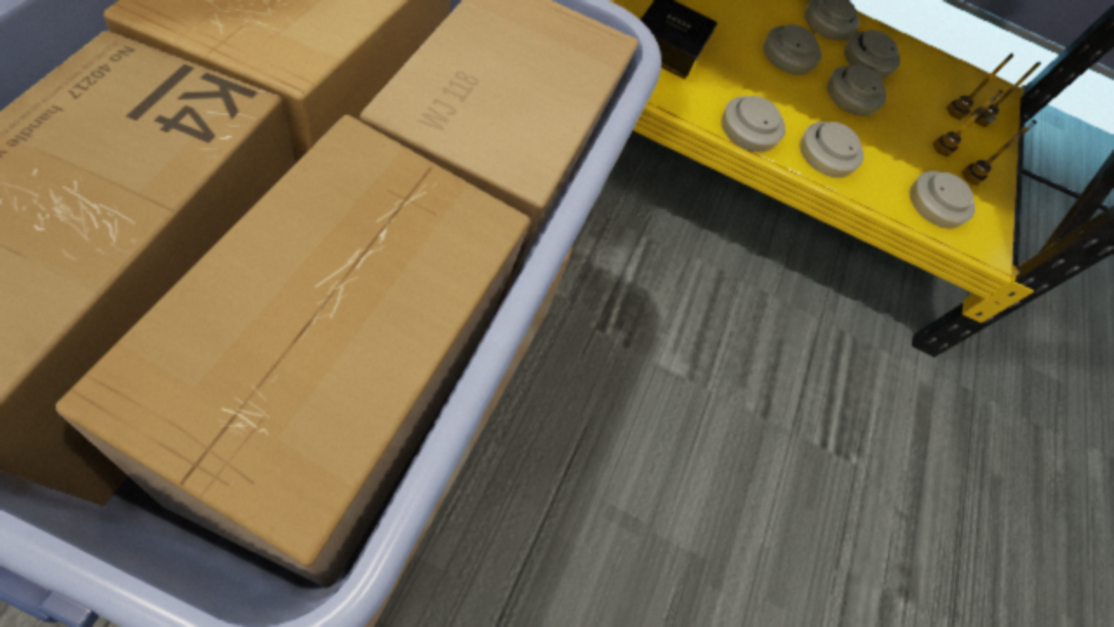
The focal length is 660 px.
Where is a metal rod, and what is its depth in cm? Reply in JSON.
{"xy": [972, 176], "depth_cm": 105.7}
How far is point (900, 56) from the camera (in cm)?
120.0
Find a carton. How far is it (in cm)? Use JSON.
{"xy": [211, 399], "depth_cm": 34.9}
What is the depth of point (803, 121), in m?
1.055
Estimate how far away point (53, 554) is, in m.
0.313
